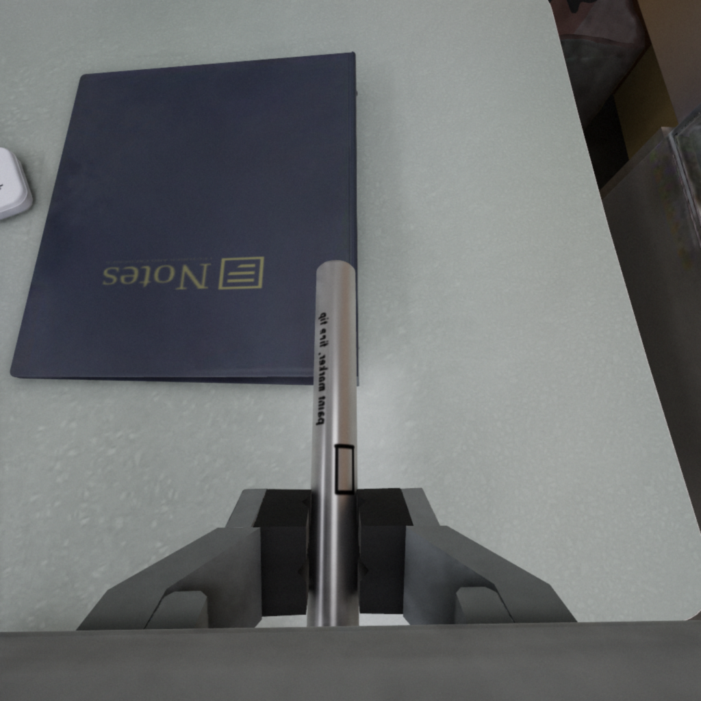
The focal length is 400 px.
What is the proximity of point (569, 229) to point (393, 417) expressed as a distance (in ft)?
0.758

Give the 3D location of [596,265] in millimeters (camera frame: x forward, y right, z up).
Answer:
(341, 212, 73)

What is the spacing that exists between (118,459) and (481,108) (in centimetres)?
44.0

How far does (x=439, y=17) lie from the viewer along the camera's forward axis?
41.4 cm

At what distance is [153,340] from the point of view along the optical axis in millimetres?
289

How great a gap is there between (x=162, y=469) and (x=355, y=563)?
24.9cm

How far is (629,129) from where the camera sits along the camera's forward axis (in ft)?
4.188

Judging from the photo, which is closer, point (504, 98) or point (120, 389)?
point (120, 389)

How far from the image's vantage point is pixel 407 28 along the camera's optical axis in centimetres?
40.8

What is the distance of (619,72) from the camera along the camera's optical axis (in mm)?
956

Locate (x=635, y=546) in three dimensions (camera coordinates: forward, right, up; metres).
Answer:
(0.281, 0.202, -0.139)

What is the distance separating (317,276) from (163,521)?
0.820ft

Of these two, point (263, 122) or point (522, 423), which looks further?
point (263, 122)

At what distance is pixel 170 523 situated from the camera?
10.85 inches

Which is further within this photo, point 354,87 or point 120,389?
point 354,87

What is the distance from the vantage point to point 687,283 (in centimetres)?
41.2

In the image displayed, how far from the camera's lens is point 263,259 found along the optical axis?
11.76 inches
